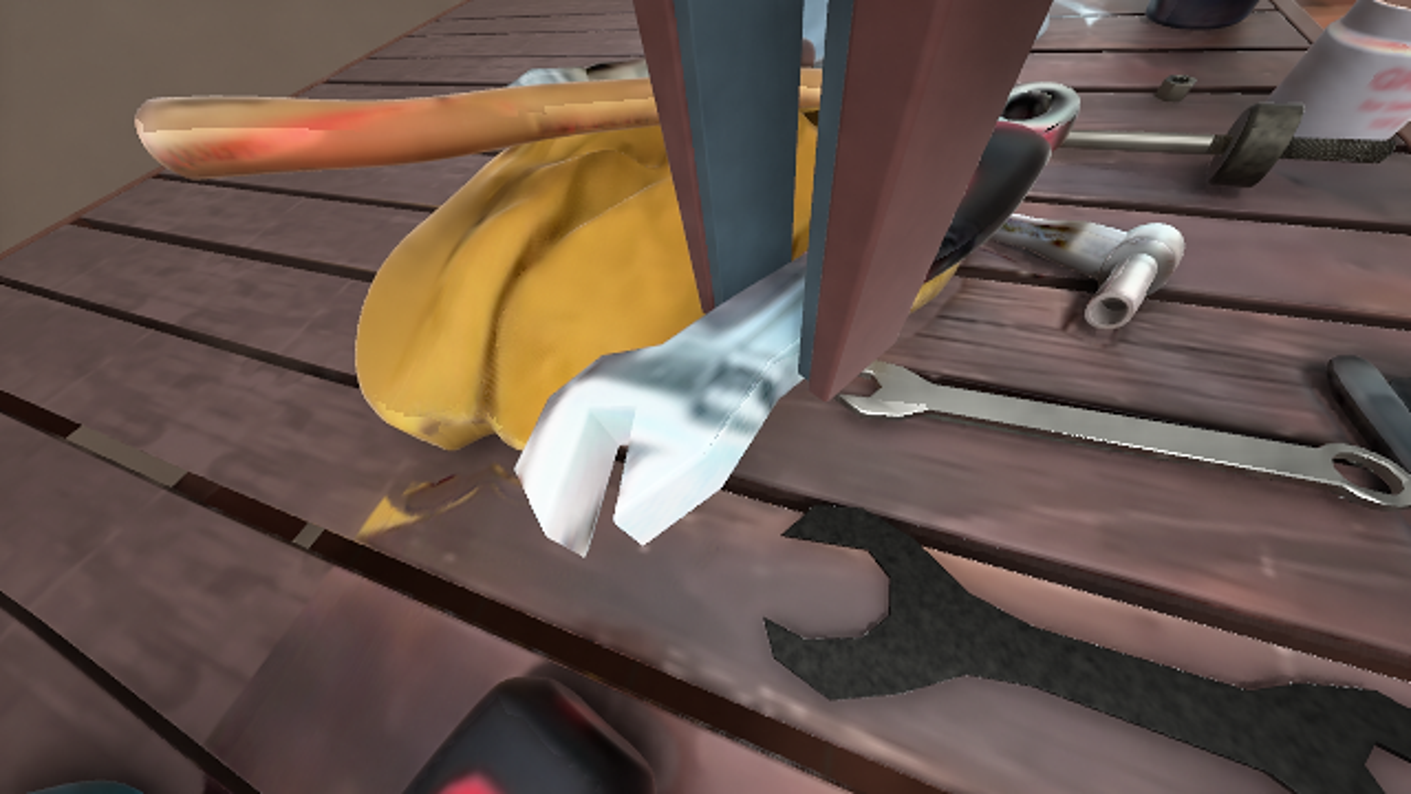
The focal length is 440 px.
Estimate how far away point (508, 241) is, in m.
0.169
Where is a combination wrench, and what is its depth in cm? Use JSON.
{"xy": [1222, 448], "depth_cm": 14.9}
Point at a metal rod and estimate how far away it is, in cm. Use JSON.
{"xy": [1235, 157], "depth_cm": 21.4}
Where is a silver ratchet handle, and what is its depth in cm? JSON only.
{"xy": [1083, 243], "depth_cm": 19.5}
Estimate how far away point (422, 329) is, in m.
0.168
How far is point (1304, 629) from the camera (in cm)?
12.5
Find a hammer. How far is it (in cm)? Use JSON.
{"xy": [373, 140], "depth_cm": 13.2}
